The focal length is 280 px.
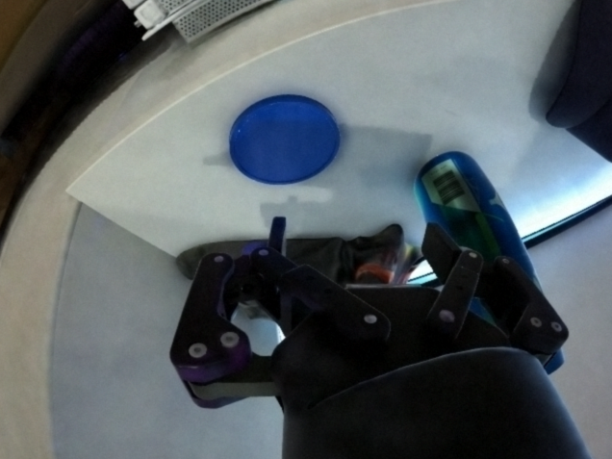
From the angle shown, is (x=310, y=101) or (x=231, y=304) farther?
(x=310, y=101)

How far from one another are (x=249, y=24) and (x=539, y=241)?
0.553 meters

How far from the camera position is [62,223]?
0.624ft

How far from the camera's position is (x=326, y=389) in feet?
0.203

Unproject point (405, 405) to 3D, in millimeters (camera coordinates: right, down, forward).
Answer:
(16, 28, 36)

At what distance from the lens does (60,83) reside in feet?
2.085

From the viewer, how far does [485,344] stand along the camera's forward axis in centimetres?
7.1

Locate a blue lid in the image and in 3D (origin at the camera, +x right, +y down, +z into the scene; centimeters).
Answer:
(299, 149), at (-0.4, -5.7, 19.1)

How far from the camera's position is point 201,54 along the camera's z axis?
227 mm

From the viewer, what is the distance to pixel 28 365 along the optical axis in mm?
130

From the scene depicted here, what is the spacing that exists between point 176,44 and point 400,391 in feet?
1.482

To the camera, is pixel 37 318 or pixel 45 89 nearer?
pixel 37 318

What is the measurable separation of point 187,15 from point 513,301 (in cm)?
36.1

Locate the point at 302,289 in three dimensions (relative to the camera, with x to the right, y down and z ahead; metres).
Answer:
(-0.001, 0.019, 0.089)

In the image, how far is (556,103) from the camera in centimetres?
13.8

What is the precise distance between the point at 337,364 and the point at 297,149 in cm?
15.4

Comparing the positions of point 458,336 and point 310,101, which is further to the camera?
point 310,101

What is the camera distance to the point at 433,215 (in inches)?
8.43
